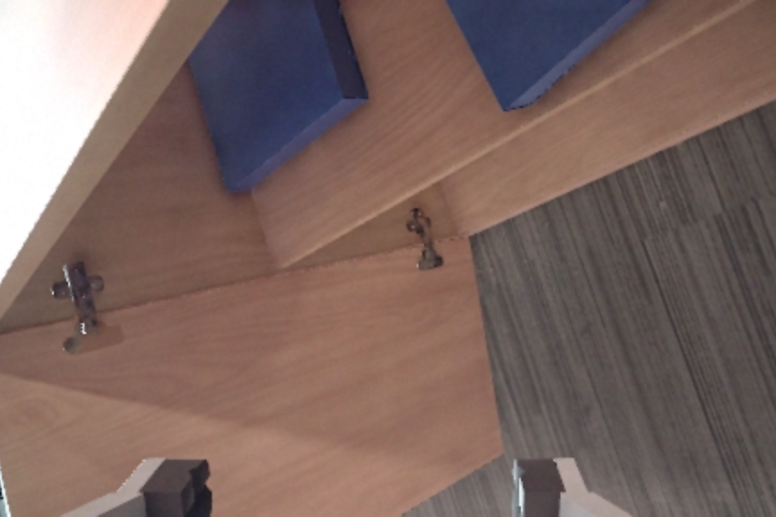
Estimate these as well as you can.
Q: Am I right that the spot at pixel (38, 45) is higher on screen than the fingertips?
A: yes
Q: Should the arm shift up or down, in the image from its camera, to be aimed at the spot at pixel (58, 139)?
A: up
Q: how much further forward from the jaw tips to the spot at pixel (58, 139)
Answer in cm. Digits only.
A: 14.9
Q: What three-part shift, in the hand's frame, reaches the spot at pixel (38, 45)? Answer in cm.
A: left 16.0, then up 12.1, then forward 15.6
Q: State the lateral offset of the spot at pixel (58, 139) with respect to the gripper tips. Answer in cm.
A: left 15.3
